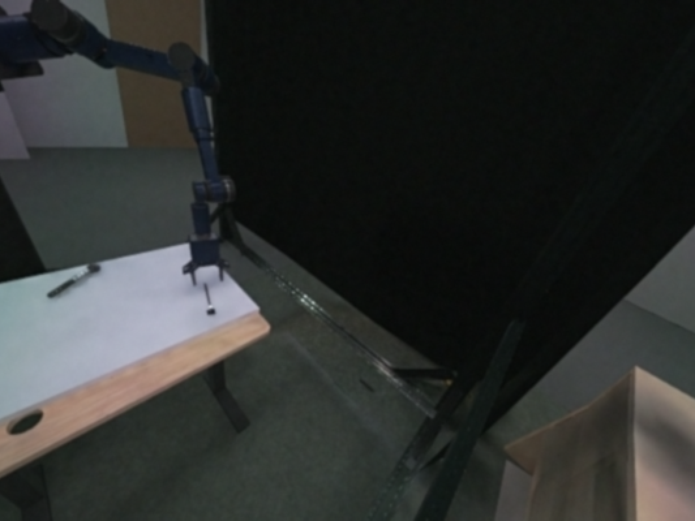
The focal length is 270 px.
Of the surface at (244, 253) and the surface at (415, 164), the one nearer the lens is the surface at (415, 164).
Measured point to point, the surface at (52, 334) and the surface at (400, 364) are 155.1 centimeters apart.
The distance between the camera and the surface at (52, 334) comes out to 74.7 centimeters.
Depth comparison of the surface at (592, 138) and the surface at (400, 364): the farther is the surface at (400, 364).
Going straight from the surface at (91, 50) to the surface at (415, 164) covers 123.0 centimeters.
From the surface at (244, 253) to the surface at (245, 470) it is 154.8 centimeters.
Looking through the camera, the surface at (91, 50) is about 76.1 centimeters away.
